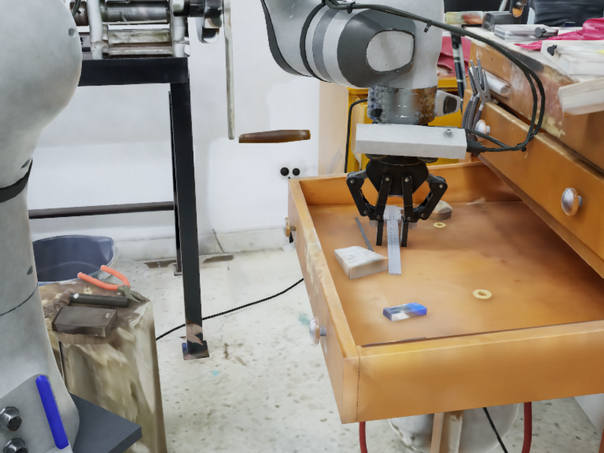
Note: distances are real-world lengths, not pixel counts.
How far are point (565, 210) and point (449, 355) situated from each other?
22.9 centimetres

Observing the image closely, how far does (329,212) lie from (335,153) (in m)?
0.906

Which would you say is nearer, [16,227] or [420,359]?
[16,227]

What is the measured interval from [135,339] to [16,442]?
800 millimetres

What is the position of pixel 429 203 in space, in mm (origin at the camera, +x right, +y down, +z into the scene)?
(172, -31, 942)

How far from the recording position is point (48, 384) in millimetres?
547

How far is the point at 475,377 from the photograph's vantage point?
0.656 m

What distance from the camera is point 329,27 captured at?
0.790 m

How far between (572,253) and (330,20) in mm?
468

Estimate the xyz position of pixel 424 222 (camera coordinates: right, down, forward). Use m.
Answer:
(0.185, -0.005, 1.055)

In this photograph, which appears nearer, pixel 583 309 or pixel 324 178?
pixel 583 309

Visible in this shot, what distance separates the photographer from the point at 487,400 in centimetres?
66.9

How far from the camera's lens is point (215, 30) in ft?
5.220

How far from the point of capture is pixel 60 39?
42.2 cm

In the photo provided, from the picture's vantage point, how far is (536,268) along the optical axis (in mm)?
919

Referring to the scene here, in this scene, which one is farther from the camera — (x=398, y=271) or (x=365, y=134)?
(x=398, y=271)

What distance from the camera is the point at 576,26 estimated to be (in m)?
2.004
